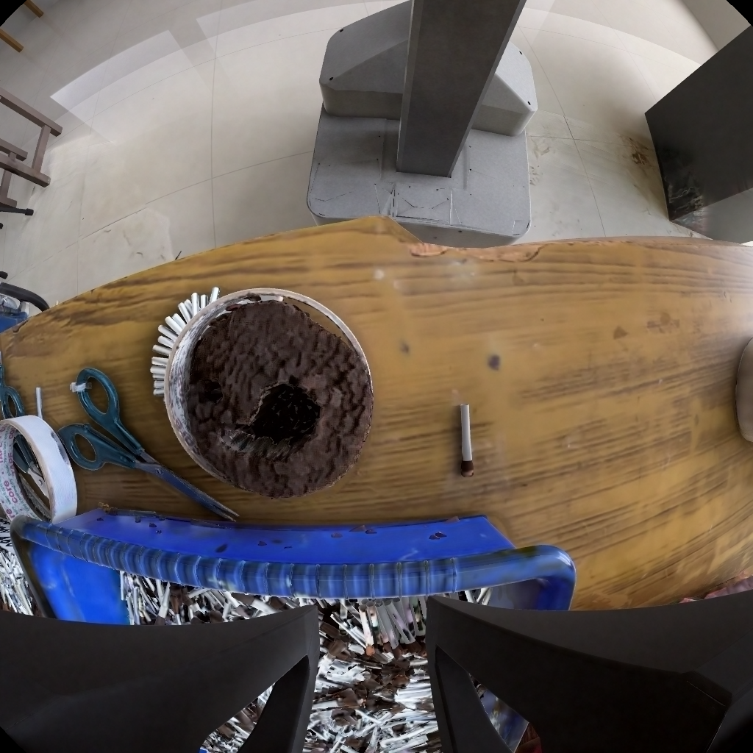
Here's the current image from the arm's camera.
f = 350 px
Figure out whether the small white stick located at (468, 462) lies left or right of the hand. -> Right.
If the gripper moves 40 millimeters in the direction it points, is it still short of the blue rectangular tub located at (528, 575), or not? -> No.
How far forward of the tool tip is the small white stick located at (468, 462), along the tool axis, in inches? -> About 3.4 inches.
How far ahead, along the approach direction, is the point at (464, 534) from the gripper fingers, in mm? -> About 72 millimeters.
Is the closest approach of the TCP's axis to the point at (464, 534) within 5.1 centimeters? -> Yes.
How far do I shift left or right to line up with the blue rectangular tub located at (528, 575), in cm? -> Right 5.0 centimeters.
